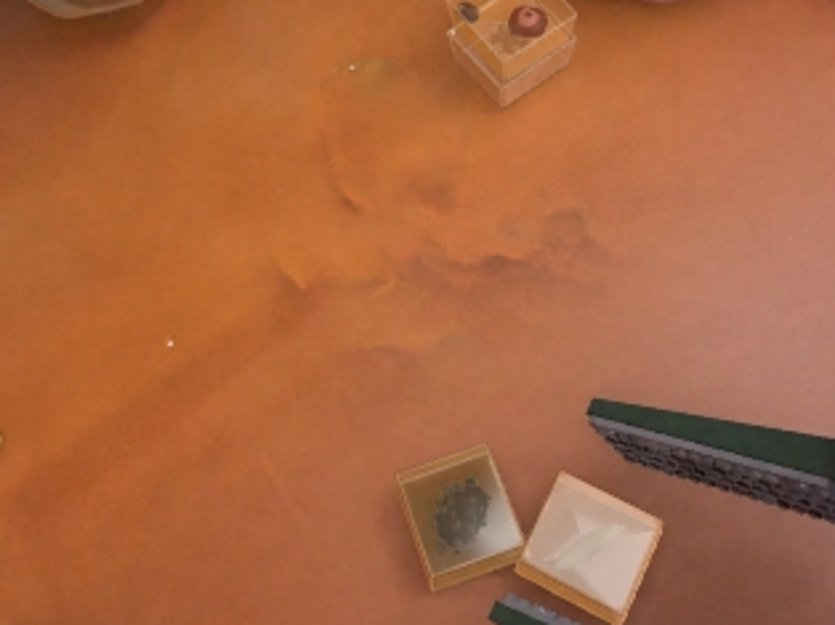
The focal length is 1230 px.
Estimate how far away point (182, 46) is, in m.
0.444
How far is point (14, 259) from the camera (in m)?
0.413
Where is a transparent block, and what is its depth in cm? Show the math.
Position in the image: (594, 554)
Edges: (535, 520), (643, 574)
Size in pixels = sqrt((643 - 535)^2 + (574 - 520)^2) = 121 px
Actual size ≈ 3.1 cm
Depth = focal length * actual size / size in pixels = 1230 * 3.1 / 121 = 31.5 cm
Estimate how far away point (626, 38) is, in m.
0.419
